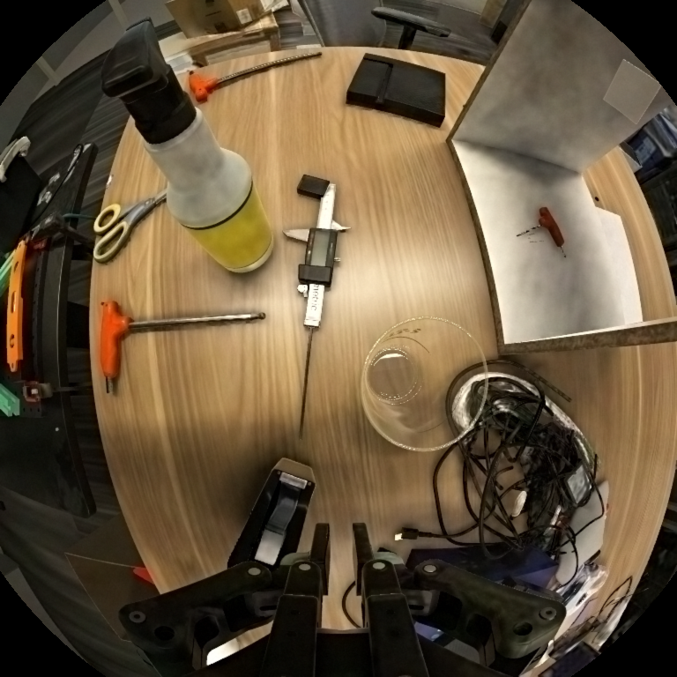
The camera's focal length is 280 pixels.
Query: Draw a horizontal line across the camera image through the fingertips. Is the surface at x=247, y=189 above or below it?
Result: Above
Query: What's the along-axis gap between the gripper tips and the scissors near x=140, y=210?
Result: 4.8 inches
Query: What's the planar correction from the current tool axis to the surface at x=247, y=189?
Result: Left by 2.6 inches and up by 8.5 inches
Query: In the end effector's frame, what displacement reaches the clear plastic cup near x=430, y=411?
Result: Right by 3.1 inches, up by 2.1 inches and forward by 4.1 inches
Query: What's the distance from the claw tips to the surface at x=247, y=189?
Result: 8.9 inches
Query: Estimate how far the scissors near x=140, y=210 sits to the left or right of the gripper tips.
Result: Left by 10.3 inches
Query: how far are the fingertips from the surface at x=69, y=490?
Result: 16.3 inches
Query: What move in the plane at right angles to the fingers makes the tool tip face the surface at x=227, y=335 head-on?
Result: Left by 4.7 inches and up by 5.0 inches
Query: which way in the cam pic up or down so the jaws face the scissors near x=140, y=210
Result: Up
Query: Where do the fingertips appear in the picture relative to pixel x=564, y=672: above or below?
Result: Above
